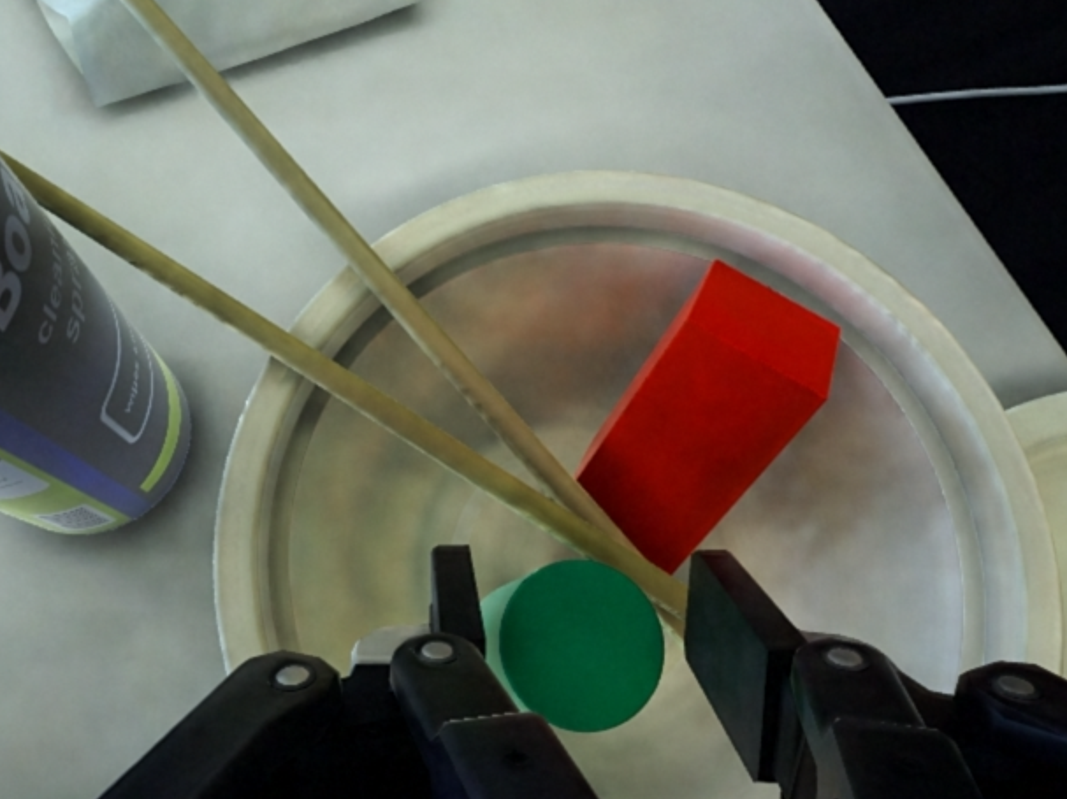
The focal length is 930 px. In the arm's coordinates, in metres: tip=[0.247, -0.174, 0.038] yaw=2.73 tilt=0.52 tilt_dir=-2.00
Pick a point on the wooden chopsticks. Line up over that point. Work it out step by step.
Wooden chopsticks: at (547, 467)
Going straight down, the gripper lands at: (532, 608)
Error right in the image ≈ -0.001 m
Error up in the image ≈ 0.026 m
Image right, in the arm's axes = (cos(yaw), sin(yaw)) = (cos(2.73), sin(2.73)) = (-0.916, 0.400)
Image up, in the arm's axes = (-sin(yaw), cos(yaw)) = (-0.400, -0.916)
Move = error right · image right + error up · image up = -0.001 · (-0.916, 0.400) + 0.026 · (-0.400, -0.916) = (-0.009, -0.024) m
Goal = tip + move = (0.247, -0.174) + (-0.009, -0.024) = (0.238, -0.198) m
Length of the move = √((-0.009)² + (-0.024)²) = 0.026 m
Lined up before the move (within 0.02 m)? 0.026 ≥ 0.02, so no
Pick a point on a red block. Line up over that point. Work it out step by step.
Red block: at (693, 434)
Going straight down, the gripper lands at: (532, 608)
Error right in the image ≈ 0.028 m
Error up in the image ≈ 0.032 m
Image right, in the arm's axes = (cos(yaw), sin(yaw)) = (cos(2.73), sin(2.73)) = (-0.916, 0.400)
Image up, in the arm's axes = (-sin(yaw), cos(yaw)) = (-0.400, -0.916)
Move = error right · image right + error up · image up = 0.028 · (-0.916, 0.400) + 0.032 · (-0.400, -0.916) = (-0.038, -0.018) m
Goal = tip + move = (0.247, -0.174) + (-0.038, -0.018) = (0.209, -0.192) m
Length of the move = √((-0.038)² + (-0.018)²) = 0.042 m
Lined up before the move (within 0.02 m)? 0.042 ≥ 0.02, so no
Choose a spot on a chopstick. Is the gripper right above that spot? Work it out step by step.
Chopstick: at (174, 273)
Going straight down, the gripper lands at: (532, 608)
Error right in the image ≈ -0.073 m
Error up in the image ≈ 0.054 m
Image right, in the arm's axes = (cos(yaw), sin(yaw)) = (cos(2.73), sin(2.73)) = (-0.916, 0.400)
Image up, in the arm's axes = (-sin(yaw), cos(yaw)) = (-0.400, -0.916)
Move = error right · image right + error up · image up = -0.073 · (-0.916, 0.400) + 0.054 · (-0.400, -0.916) = (0.045, -0.079) m
Goal = tip + move = (0.247, -0.174) + (0.045, -0.079) = (0.292, -0.253) m
Length of the move = √(0.045² + (-0.079)²) = 0.091 m
Lined up (within 0.02 m)? 0.091 ≥ 0.02, so no
